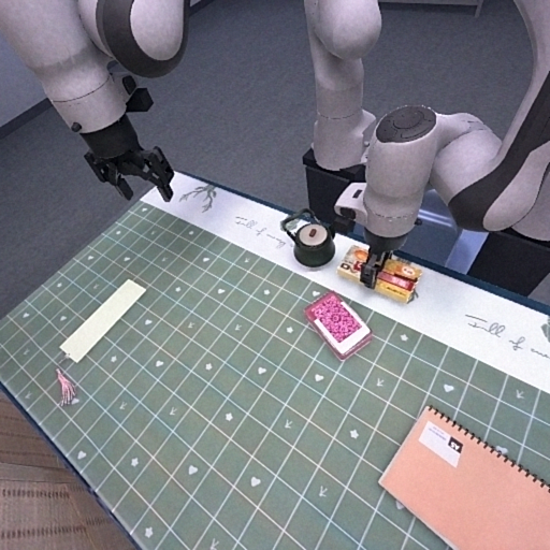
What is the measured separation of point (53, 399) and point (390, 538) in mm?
660

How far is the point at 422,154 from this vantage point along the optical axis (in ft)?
1.355

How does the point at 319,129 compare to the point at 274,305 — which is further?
the point at 319,129

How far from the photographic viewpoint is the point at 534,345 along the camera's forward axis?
1.932 ft

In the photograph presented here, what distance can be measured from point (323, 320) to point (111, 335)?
1.548 feet

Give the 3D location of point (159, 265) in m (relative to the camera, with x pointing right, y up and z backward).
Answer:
(-0.290, 0.023, -0.835)

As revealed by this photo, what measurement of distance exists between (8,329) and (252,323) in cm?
60.2

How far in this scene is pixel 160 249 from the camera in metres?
0.866

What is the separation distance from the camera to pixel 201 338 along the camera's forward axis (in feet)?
2.296

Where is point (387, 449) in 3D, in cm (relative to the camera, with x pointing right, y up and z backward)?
(18.1, -28.1, -53.4)

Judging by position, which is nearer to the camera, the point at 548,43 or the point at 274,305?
the point at 548,43

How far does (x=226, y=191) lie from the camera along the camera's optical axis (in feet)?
3.138

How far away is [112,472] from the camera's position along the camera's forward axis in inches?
22.82

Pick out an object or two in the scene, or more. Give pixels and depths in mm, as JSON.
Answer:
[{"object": "yellow food box", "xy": [393, 280], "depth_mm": 666}, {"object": "dark green kettle", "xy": [306, 257], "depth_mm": 724}, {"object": "pink spiral notebook", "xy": [462, 494], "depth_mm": 480}, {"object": "cream bookmark", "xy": [126, 294], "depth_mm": 795}, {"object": "pink patterned packet", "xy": [337, 318], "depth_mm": 645}, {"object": "round kettle lid", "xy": [307, 234], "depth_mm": 721}]

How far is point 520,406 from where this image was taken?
539 millimetres

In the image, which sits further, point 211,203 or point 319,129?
point 211,203

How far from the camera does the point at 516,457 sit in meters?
0.503

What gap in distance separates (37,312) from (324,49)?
2.987ft
